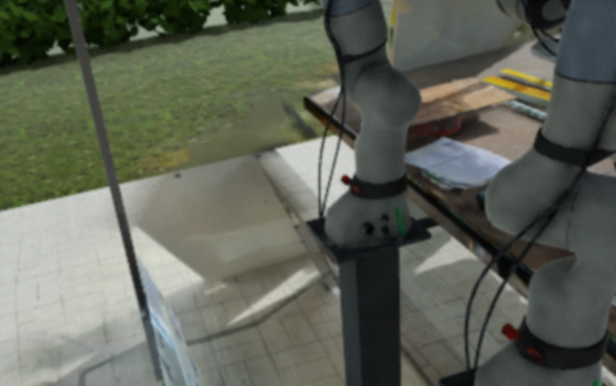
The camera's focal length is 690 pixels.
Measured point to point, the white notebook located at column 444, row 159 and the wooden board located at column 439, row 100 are 0.9 ft apart.
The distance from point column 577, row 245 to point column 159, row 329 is 5.1 ft.
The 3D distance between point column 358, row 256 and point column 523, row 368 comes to 1.8 ft.
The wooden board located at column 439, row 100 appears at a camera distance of 7.0 ft.
